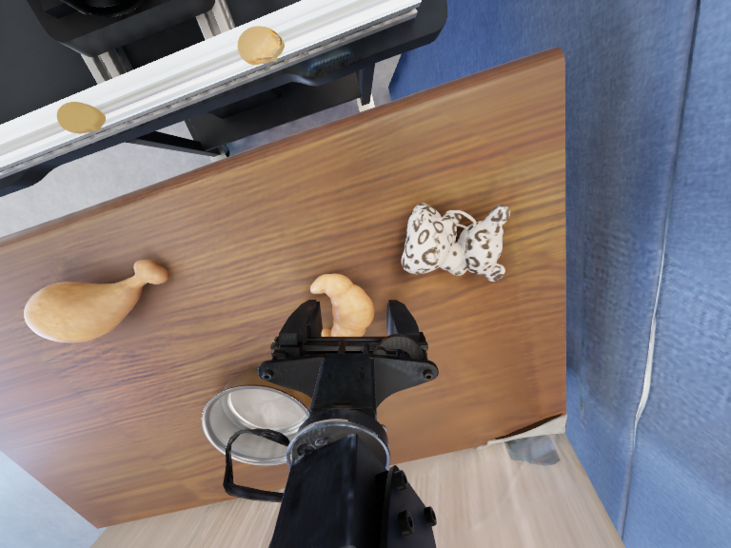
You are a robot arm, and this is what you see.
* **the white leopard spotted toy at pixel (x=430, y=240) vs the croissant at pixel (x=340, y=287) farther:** the croissant
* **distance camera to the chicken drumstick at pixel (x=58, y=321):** 16.8 cm
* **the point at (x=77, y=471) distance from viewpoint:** 27.9 cm
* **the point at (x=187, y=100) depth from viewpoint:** 19.9 cm
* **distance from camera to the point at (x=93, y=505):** 30.2 cm
